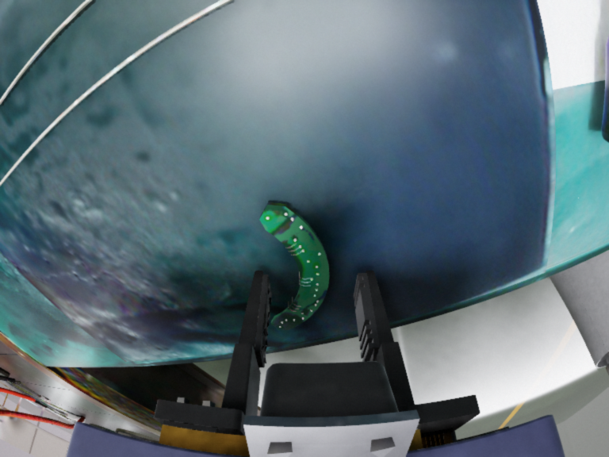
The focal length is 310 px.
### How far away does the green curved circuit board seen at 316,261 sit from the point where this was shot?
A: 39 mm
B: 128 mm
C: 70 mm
B

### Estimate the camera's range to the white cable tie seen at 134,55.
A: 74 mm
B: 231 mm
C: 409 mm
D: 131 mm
A

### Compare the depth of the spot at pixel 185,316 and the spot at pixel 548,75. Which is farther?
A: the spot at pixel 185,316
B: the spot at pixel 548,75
A

